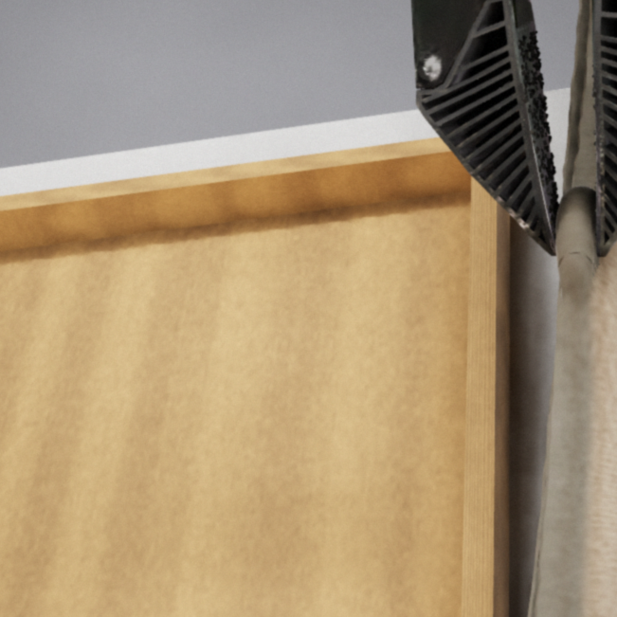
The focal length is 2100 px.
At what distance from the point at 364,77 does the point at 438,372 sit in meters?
1.484

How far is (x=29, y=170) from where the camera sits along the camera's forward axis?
2.471ft

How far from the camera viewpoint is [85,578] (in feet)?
1.933

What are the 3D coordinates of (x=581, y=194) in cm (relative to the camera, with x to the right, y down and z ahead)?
(6.9, -2.9, 53.5)

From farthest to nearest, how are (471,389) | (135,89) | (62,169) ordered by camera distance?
(135,89) → (62,169) → (471,389)

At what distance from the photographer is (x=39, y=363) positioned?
66.2cm

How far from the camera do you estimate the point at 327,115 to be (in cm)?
205.0

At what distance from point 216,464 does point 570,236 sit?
13.9 centimetres

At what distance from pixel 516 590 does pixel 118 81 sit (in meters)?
1.657

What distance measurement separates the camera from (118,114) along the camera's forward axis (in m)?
2.127

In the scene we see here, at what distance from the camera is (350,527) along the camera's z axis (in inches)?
22.88

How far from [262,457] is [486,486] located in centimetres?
7.9

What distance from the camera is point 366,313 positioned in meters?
0.645

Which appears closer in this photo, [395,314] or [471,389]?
[471,389]

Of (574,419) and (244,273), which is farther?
(244,273)

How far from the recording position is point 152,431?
2.058 ft

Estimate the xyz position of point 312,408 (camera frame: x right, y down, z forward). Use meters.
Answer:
(0.001, 0.030, 0.619)
